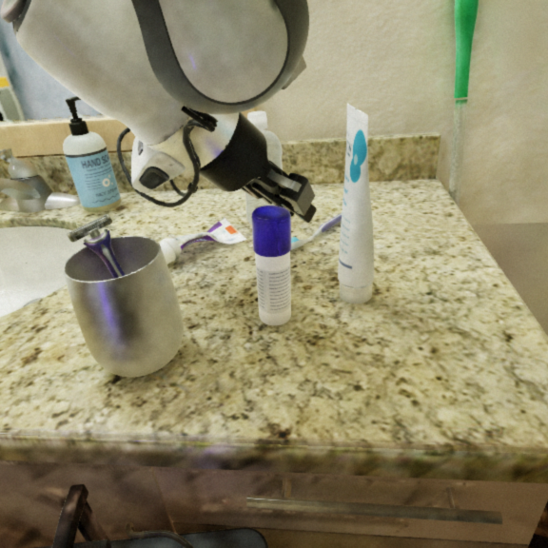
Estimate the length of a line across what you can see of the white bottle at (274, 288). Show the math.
Real size ≈ 3.3 cm
Opposite edges: (257, 289), (291, 288)
Size in the image = √((291 − 257)² + (289 − 288)²) = 34 px
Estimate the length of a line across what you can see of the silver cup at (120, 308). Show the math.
Real size ≈ 8.1 cm
Opposite edges: (78, 323), (174, 291)
Size in the image = √((174 − 78)² + (323 − 291)²) = 101 px
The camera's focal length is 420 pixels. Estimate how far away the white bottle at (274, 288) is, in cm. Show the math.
Depth = focal length × real size ÷ size in the image = 420 × 3.3 ÷ 34 = 40.8 cm
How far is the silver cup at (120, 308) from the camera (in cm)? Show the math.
Depth = focal length × real size ÷ size in the image = 420 × 8.1 ÷ 101 = 33.7 cm
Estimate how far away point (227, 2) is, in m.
0.220
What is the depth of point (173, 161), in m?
0.390
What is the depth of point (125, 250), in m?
0.390
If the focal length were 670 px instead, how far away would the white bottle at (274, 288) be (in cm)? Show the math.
Depth = focal length × real size ÷ size in the image = 670 × 3.3 ÷ 34 = 65.0 cm
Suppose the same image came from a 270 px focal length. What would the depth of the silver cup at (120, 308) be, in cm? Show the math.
Depth = focal length × real size ÷ size in the image = 270 × 8.1 ÷ 101 = 21.7 cm
